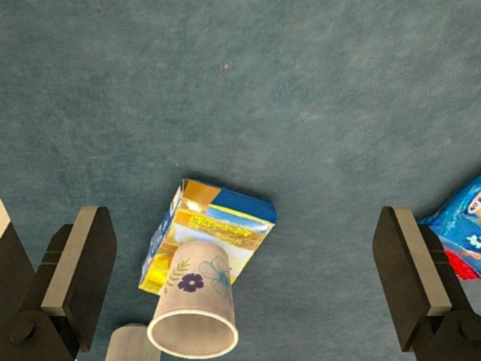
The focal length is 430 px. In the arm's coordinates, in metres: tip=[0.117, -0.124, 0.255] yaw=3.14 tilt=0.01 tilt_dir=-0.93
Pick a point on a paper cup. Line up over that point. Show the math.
Paper cup: at (192, 301)
Spot straight below the gripper: (243, 10)
Gap right in the picture ≈ -0.040 m
Gap up in the picture ≈ -0.188 m
Picture right, in the arm's axes = (cos(yaw), sin(yaw)) = (cos(3.14), sin(3.14)) = (-1.000, 0.002)
Picture up, in the arm's axes = (-sin(yaw), cos(yaw)) = (-0.002, -1.000)
Move = gap right * picture right + gap up * picture up = -0.040 * (-1.000, 0.002) + (-0.188) * (-0.002, -1.000) = (0.040, 0.188) m
Goal = tip + move = (0.117, -0.124) + (0.040, 0.188) = (0.157, 0.064) m
Distance to move = sqrt(0.040^2 + 0.188^2) = 0.192 m
Lined up before moving (within 0.02 m)? 0.192 >= 0.02, so no
